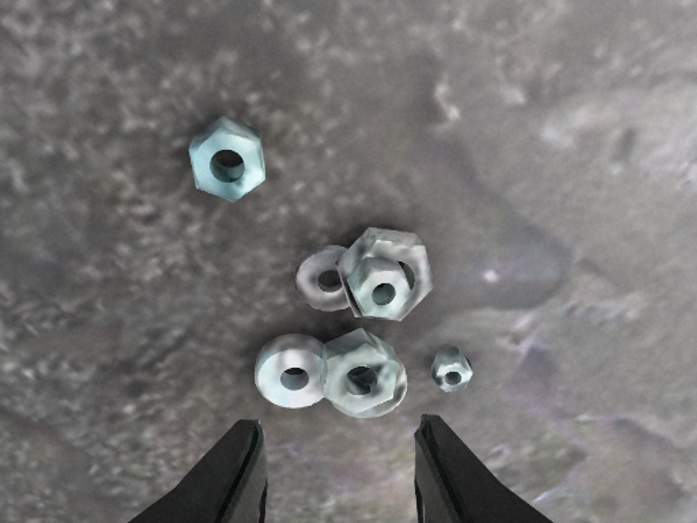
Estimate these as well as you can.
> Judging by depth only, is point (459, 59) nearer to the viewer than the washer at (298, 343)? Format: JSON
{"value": true}
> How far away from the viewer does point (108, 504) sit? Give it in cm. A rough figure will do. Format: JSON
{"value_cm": 23}
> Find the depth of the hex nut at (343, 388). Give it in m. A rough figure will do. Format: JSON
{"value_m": 0.19}
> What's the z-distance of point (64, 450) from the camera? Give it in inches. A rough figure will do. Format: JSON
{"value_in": 9}
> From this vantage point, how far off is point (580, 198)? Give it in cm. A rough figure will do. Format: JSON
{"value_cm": 19}
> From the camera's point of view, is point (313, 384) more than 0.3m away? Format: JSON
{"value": false}
